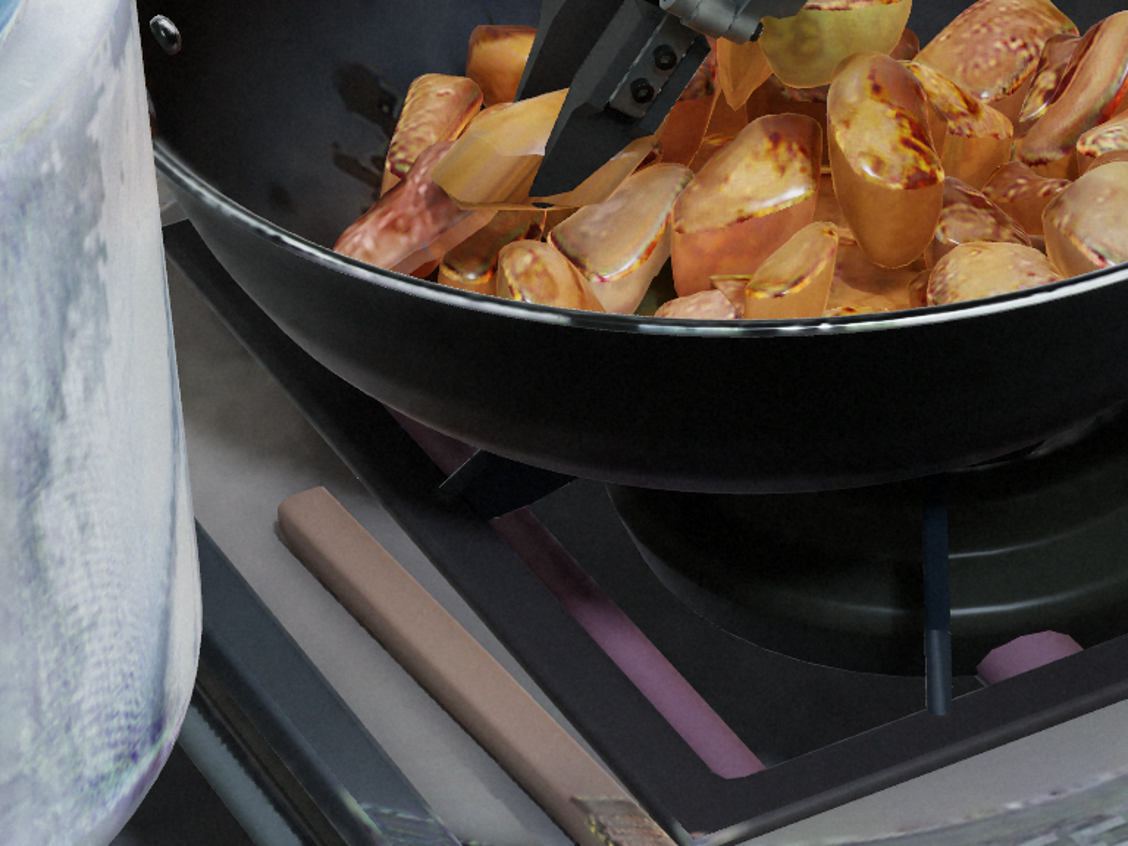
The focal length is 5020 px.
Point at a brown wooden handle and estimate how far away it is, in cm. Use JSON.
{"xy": [384, 605], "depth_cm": 120.1}
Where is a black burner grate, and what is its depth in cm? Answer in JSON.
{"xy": [400, 467], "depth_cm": 126.3}
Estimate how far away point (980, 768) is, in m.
1.155
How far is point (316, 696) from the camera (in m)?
1.187
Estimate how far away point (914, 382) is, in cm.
113.5
